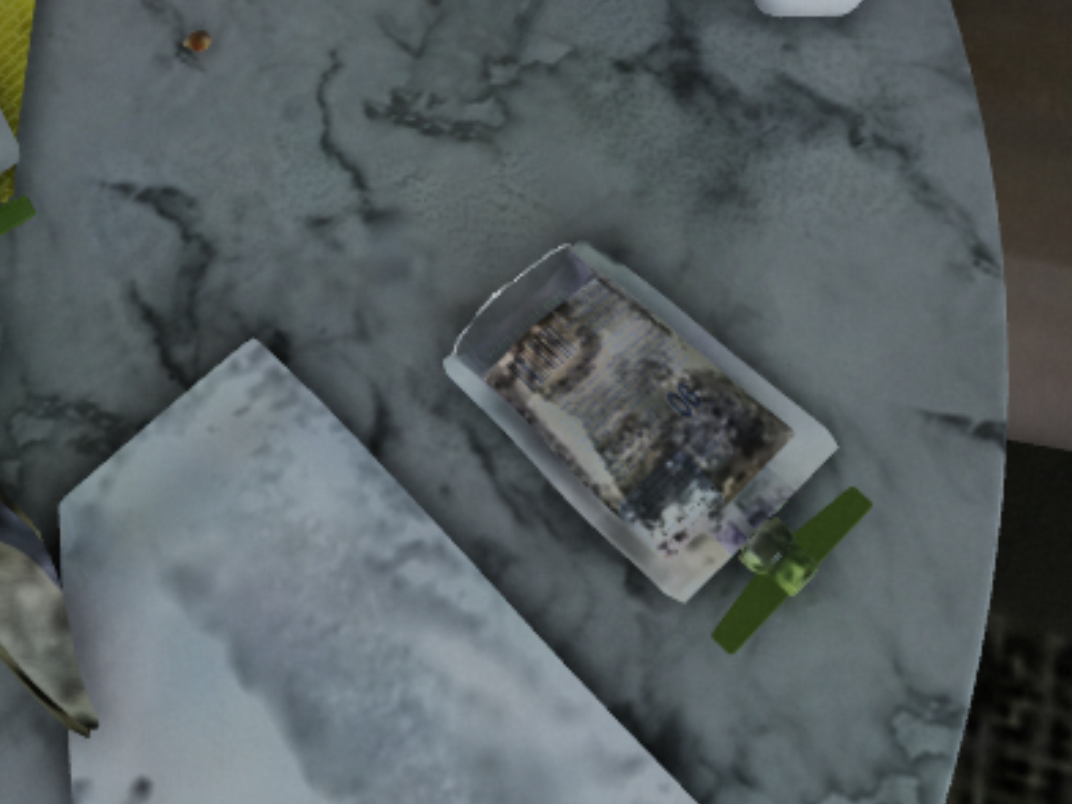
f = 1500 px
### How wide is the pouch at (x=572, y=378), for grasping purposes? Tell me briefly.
About 0.07 m.

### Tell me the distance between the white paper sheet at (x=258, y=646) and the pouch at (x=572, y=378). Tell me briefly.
approx 0.13 m

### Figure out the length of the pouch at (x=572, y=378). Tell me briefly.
It measures roughly 0.11 m.

